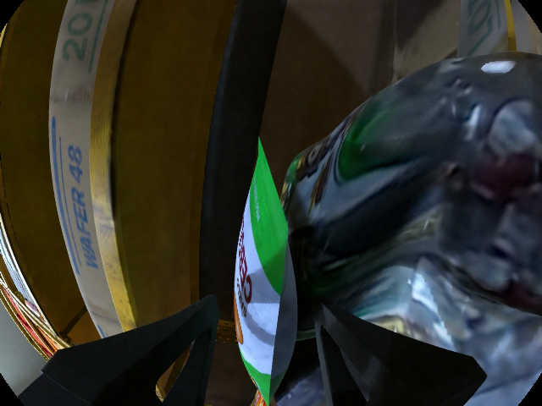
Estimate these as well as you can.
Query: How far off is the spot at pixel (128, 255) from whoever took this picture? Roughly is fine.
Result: It's roughly 0.23 m from the lens.
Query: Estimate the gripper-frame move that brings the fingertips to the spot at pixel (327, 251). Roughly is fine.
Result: It's 0.03 m right, 0.03 m up and 0.01 m forward.
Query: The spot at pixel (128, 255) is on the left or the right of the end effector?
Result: From what I can see, left.
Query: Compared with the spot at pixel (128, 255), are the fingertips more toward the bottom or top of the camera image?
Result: The fingertips are nearer the bottom of the camera image than the spot at pixel (128, 255).
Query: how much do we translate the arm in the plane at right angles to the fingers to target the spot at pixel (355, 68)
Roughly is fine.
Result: Shift 0.16 m right and 0.24 m up.
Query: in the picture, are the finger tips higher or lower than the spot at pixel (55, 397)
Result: In the picture, the finger tips appear higher than the spot at pixel (55, 397).
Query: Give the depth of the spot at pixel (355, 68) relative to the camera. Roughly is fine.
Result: Estimated at 0.34 m.
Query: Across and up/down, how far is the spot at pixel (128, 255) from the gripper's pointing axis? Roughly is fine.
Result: To line the gripper up with the spot at pixel (128, 255) in its own frame, it should move 0.17 m left and 0.05 m down.
